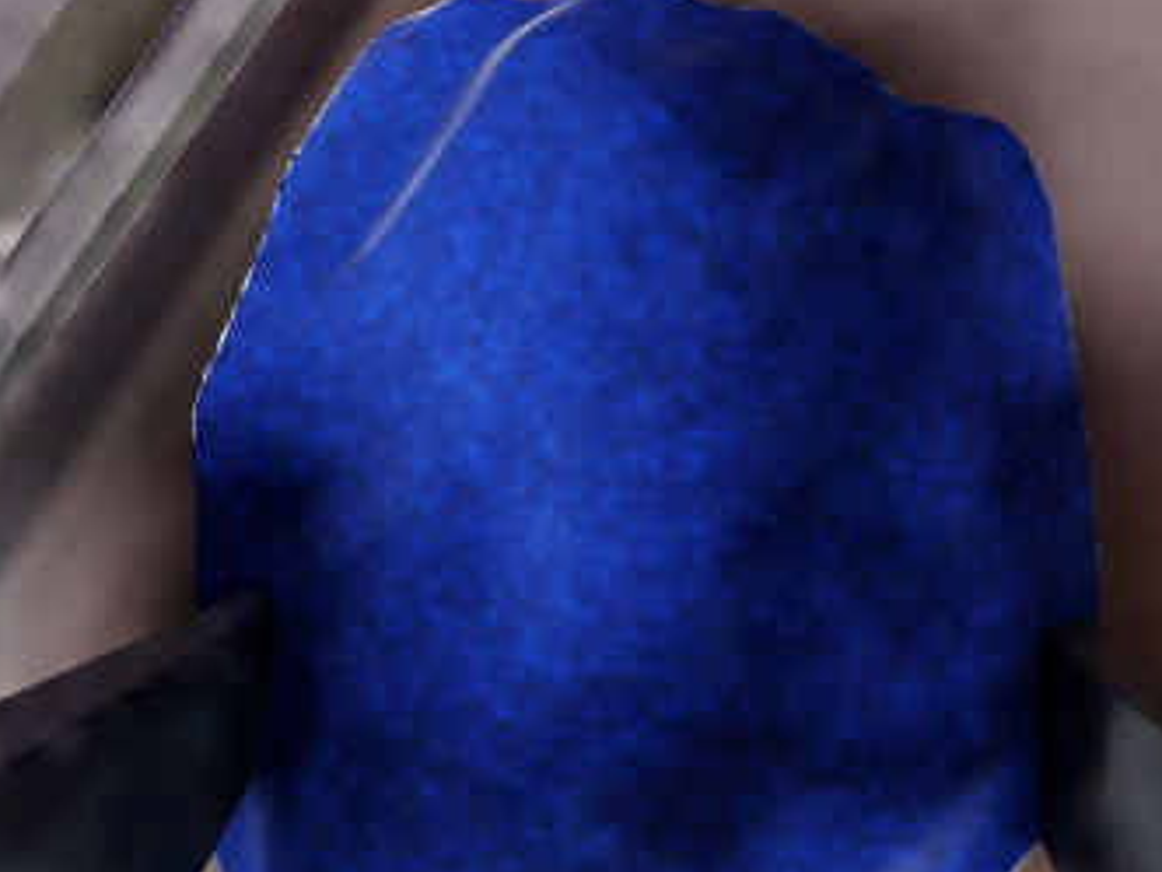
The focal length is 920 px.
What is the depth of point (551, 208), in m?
0.095
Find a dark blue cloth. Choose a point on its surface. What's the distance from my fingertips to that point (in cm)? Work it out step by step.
Where the fingertips would meet: pixel (626, 634), depth ≈ 10.8 cm
Dark blue cloth: pixel (526, 551), depth ≈ 9.3 cm
Ahead = object depth - fingertip depth = 9.3 - 10.8 = -1.5 cm
Right of the fingertips ≈ -0.9 cm
Down from the fingertips ≈ -1.2 cm
Total distance = √(ahead² + right² + down²) = √((-1.5)² + (-0.9)² + (-1.2)²) = 2.1 cm
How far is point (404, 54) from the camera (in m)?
0.100
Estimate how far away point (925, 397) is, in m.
0.091
